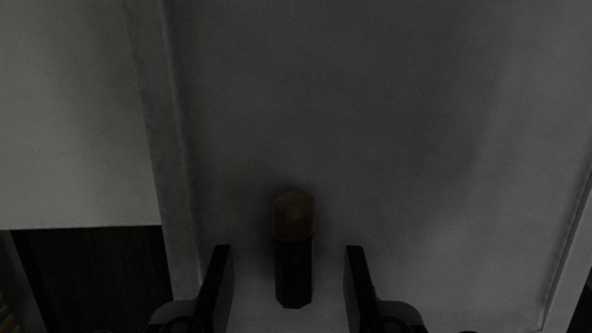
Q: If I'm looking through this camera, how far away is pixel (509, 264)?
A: 16.6 cm
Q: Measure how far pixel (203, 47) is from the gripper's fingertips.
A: 8.5 cm
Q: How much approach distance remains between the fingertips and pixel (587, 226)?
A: 0.7 cm
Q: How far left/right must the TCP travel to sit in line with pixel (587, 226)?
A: 11.7 cm to the right
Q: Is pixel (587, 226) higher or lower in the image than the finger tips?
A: higher
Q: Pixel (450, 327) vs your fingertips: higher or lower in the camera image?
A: lower
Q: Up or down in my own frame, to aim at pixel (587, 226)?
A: up
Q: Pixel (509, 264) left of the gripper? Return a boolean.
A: false
